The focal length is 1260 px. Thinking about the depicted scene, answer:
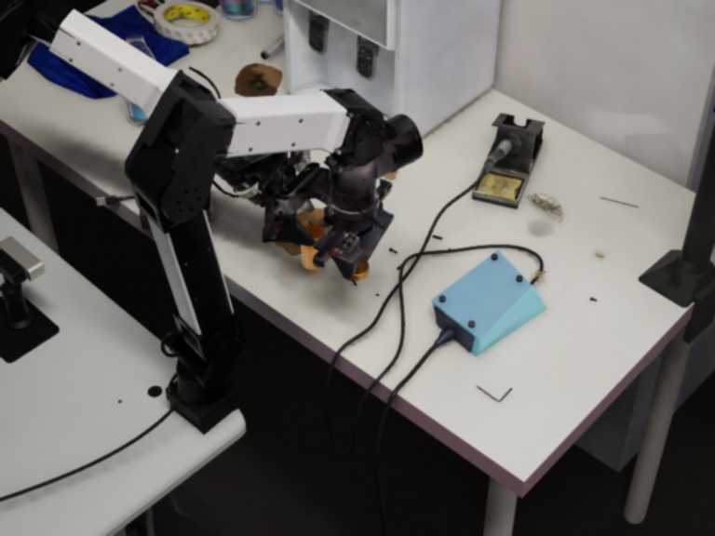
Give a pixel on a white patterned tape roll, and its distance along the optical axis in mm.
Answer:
[188, 36], 2168 mm

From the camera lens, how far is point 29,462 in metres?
1.553

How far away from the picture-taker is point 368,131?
4.784 ft

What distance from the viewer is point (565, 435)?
1594 mm

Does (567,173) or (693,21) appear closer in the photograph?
(693,21)

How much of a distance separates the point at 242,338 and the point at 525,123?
727 mm

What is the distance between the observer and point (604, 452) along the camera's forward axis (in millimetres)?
2441

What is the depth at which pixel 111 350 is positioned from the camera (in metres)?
1.682

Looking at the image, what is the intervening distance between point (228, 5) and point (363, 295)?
0.713 meters

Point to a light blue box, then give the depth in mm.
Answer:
(479, 311), 1692 mm

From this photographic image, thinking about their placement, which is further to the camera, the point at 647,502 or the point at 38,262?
the point at 647,502

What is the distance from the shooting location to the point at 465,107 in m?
2.069

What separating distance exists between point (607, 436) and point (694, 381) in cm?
26.7

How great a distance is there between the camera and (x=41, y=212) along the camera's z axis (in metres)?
2.315

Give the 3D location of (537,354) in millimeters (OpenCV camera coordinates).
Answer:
(241, 115, 1691)

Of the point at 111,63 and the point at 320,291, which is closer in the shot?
the point at 111,63

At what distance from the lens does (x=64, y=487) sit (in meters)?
1.528

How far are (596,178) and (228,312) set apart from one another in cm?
71.3

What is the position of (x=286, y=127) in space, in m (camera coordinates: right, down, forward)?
(-0.078, -0.153, 1.379)
